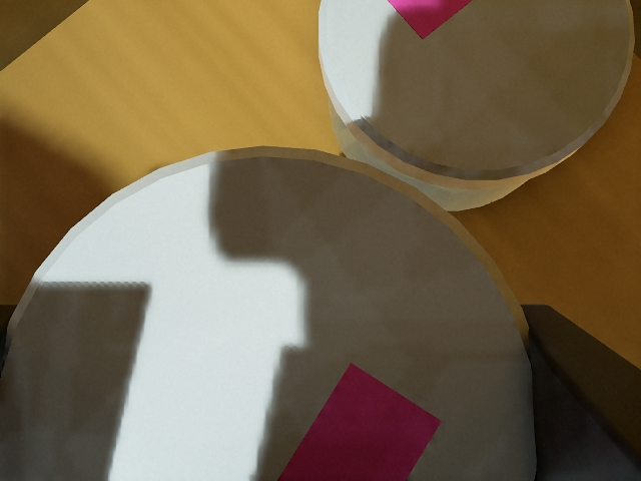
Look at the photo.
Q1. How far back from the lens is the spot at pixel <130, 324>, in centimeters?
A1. Estimated at 8.0 cm.

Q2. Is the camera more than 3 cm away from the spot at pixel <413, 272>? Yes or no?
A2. Yes.

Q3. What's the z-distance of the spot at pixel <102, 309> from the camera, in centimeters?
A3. It's roughly 8.0 cm from the lens.

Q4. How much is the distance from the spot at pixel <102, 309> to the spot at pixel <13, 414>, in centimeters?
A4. Around 1.4 cm, point to point.

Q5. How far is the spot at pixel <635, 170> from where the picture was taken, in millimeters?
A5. Roughly 179 mm from the viewpoint.

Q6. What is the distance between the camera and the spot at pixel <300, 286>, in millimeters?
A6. Close to 80 mm.

